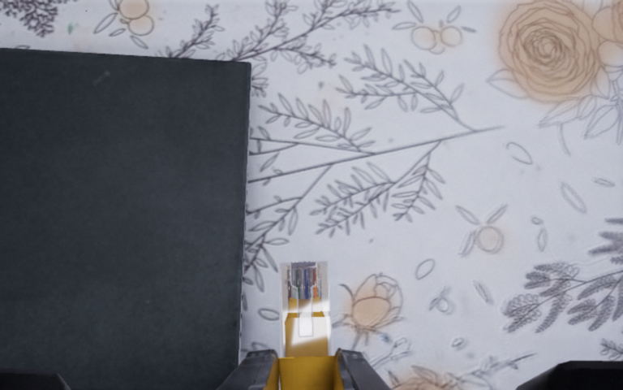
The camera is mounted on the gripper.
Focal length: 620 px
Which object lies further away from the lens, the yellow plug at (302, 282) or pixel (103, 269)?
pixel (103, 269)
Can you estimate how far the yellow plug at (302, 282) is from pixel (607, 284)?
13.0 centimeters
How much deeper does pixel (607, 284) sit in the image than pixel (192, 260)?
3.7 centimeters
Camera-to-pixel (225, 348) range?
17.5 centimeters
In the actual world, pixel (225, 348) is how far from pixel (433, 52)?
12.9 centimeters
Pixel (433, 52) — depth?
22.8 centimeters
